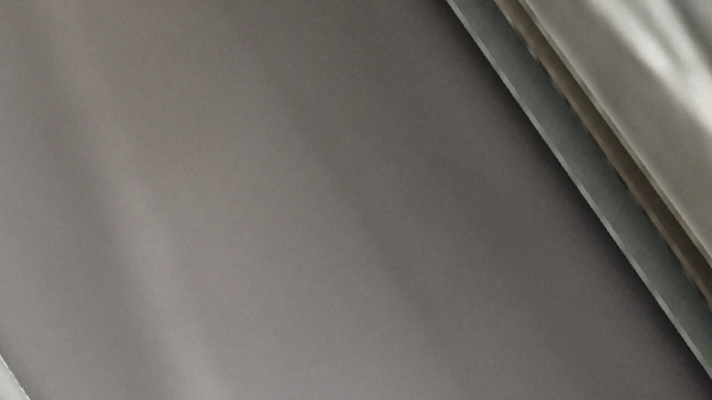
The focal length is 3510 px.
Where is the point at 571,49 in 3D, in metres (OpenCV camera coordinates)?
(0.023, -0.016, 0.372)

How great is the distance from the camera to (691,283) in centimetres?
36.2

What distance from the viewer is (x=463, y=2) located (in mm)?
387

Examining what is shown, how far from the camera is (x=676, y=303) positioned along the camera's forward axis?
367mm

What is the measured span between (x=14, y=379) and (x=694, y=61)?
0.262ft

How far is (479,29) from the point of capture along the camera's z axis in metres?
0.39

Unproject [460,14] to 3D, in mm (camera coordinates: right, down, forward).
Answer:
(12, -20, 387)

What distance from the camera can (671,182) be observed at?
363mm

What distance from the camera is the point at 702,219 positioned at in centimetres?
36.0

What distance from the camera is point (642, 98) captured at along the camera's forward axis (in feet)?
1.21

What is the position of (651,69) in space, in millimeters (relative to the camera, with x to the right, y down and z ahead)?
(31, -14, 371)

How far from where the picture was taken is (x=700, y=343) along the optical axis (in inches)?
14.34

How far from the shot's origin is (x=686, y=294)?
0.37m
